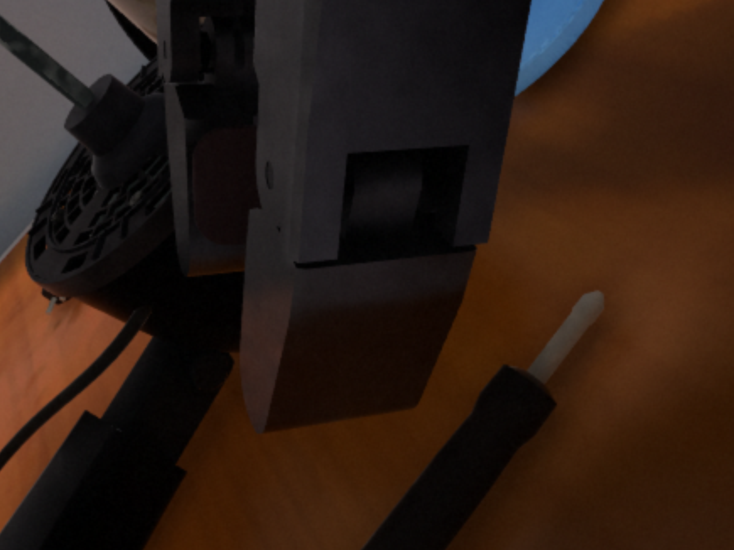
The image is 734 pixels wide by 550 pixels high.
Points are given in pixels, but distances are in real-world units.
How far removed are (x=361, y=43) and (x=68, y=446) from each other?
0.844 ft

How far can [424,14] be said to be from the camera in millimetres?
127

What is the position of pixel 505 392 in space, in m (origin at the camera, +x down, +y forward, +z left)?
(0.031, 0.241, -0.036)

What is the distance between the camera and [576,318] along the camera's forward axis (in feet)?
0.815

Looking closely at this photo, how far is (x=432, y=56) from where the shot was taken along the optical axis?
0.131m

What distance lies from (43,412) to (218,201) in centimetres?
16.9

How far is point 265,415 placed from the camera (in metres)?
0.172

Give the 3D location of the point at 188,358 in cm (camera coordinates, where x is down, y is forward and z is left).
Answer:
(3.2, 33.7, 6.8)

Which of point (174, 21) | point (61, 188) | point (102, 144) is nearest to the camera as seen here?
point (174, 21)

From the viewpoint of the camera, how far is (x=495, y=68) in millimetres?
136

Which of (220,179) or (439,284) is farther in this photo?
(220,179)

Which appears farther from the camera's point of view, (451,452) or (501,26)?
(451,452)

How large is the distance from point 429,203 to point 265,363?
44 millimetres

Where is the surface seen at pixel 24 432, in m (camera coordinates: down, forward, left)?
(0.064, 0.356, 0.139)

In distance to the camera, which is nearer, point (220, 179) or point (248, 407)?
point (248, 407)

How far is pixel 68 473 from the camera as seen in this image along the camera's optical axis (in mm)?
323

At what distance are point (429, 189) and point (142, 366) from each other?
21.5 centimetres

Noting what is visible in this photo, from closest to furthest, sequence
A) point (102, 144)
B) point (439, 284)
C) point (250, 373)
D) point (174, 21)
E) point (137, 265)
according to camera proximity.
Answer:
point (439, 284) → point (250, 373) → point (174, 21) → point (137, 265) → point (102, 144)

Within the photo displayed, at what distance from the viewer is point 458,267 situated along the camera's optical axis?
0.156m

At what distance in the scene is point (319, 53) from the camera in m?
0.124

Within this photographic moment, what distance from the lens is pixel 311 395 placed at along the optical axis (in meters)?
0.171

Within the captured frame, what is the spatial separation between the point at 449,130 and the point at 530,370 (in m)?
0.123

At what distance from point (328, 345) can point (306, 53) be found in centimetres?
5.6
